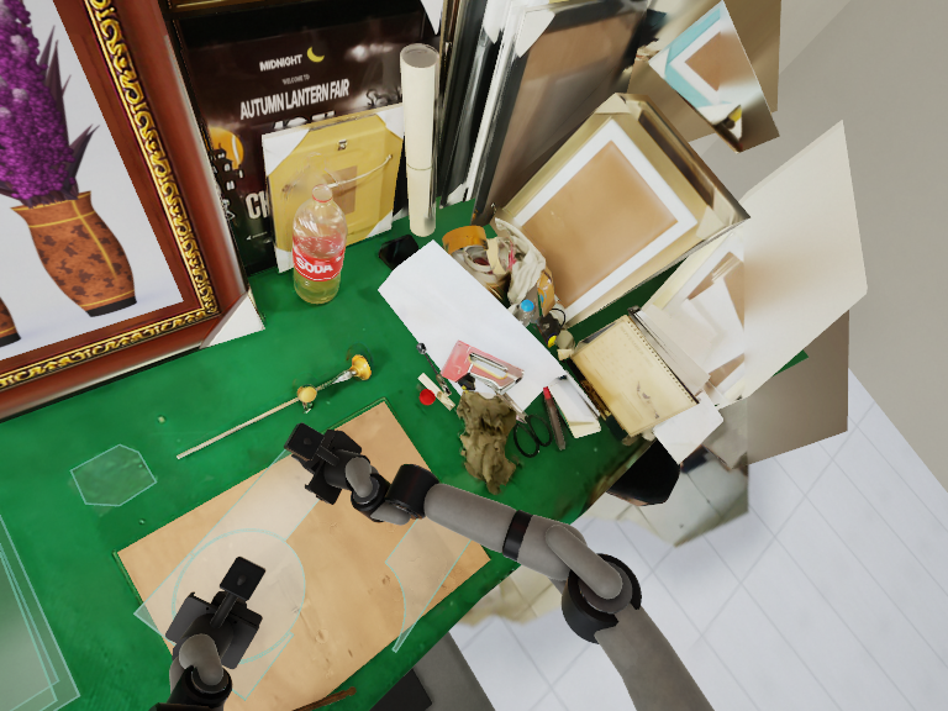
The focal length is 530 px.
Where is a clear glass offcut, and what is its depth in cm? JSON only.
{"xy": [420, 557], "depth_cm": 90.1}
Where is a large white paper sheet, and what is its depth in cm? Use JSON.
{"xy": [416, 289], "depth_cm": 109.6}
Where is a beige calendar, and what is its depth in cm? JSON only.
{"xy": [636, 372], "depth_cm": 102.6}
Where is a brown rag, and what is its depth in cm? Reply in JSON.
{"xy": [483, 412], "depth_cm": 102.0}
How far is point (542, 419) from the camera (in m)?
1.07
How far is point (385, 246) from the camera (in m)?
1.11
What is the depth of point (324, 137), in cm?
83.1
